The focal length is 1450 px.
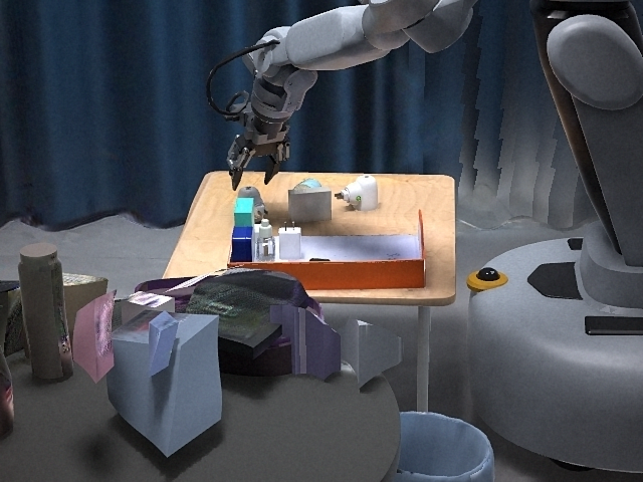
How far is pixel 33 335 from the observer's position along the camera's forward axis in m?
1.82

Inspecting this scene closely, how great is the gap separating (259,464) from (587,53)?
0.88 meters

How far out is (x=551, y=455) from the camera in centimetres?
231.2

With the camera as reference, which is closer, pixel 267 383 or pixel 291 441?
pixel 291 441

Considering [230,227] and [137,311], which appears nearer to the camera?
[137,311]

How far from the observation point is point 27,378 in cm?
185.8

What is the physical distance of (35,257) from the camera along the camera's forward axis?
69.76 inches

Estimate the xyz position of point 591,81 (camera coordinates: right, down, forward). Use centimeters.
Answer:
(40.8, -24.1, 218.6)

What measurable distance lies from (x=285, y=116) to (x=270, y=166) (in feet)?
0.53

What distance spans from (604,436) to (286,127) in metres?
0.72

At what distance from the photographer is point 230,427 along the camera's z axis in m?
1.73

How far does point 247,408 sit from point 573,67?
2.550ft

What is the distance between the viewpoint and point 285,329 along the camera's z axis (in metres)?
1.84

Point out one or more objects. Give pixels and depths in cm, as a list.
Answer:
- purple bag [309,340]: 183.4 cm
- pink box [99,343]: 160.9 cm
- flask [45,308]: 179.8 cm
- blue tin box [247,247]: 221.6 cm
- grey angular block [374,340]: 182.5 cm

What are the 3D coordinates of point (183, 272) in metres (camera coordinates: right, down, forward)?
(-0.220, 0.050, 2.308)

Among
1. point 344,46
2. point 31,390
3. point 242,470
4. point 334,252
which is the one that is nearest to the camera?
point 242,470

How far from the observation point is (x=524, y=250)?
259.8 cm

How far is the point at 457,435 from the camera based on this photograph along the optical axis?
207.3cm
